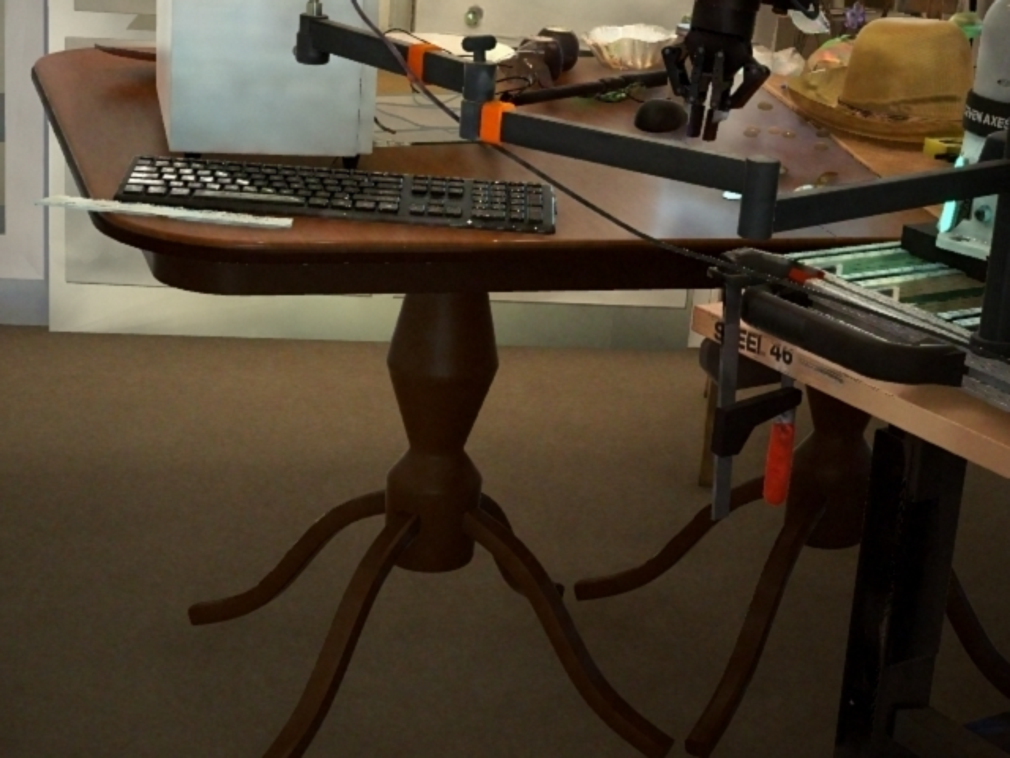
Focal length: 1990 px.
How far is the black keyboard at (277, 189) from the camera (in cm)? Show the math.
Actual span ≈ 45.2 cm
Edges: (121, 178), (556, 209)
Span in the image = sqrt((556 - 121)^2 + (209 - 178)^2) = 436 px
Distance = focal length * actual span / span in the image = 1990 * 45.2 / 436 = 206.3 cm
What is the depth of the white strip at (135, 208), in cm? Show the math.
Actual span ≈ 25.5 cm
Edges: (41, 199), (291, 225)
Span in the image = sqrt((291 - 41)^2 + (225 - 199)^2) = 251 px
Distance = focal length * actual span / span in the image = 1990 * 25.5 / 251 = 202.2 cm
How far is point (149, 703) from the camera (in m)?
2.644
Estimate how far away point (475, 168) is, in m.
2.283
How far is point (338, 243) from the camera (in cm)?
194.6
